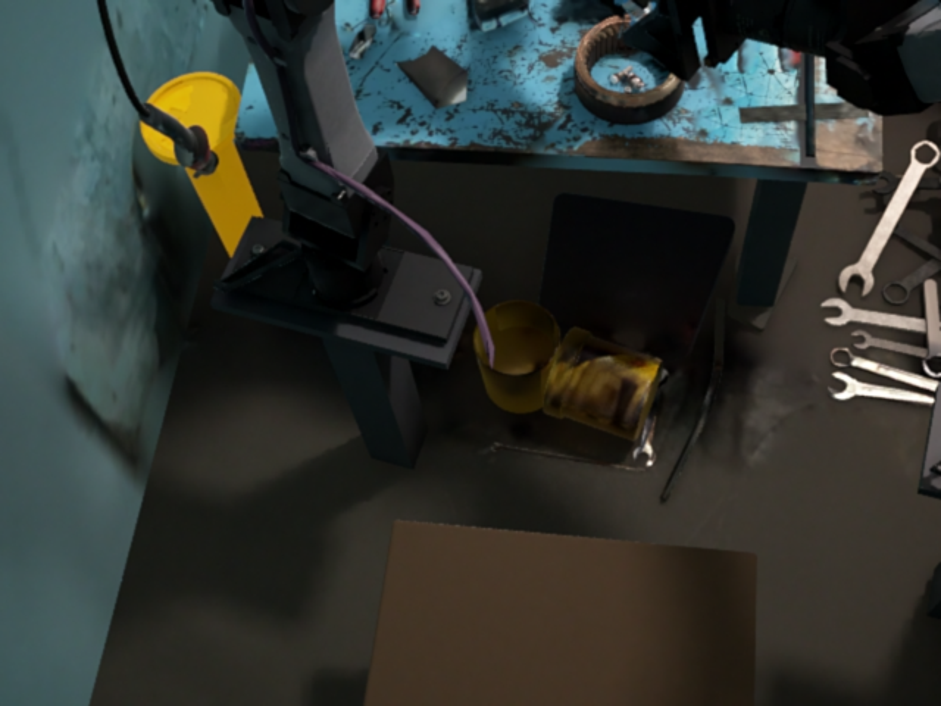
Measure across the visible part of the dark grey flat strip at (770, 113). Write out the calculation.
True size ~ 6.1 cm
Edge pixels: (739, 115), (805, 112)
Size in pixels = sqrt((805 - 739)**2 + (115 - 112)**2) = 66 px
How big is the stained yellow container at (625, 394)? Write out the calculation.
True size ~ 11.7 cm
Edge pixels: (553, 367), (652, 401)
Size in pixels = sqrt((652 - 553)**2 + (401 - 367)**2) = 105 px
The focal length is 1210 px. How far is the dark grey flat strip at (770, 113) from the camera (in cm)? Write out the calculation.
Distance from the camera = focal length * true size / size in pixels = 1210 * 6.1 / 66 = 111.8 cm
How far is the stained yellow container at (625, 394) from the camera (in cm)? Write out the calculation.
Distance from the camera = focal length * true size / size in pixels = 1210 * 11.7 / 105 = 134.8 cm
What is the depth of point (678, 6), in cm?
92.4
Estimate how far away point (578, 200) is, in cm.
148.6
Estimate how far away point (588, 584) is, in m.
1.070
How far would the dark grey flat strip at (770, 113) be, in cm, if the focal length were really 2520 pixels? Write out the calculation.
Distance from the camera = focal length * true size / size in pixels = 2520 * 6.1 / 66 = 232.9 cm
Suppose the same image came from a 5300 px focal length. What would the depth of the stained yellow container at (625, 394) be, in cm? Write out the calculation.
Distance from the camera = focal length * true size / size in pixels = 5300 * 11.7 / 105 = 590.6 cm
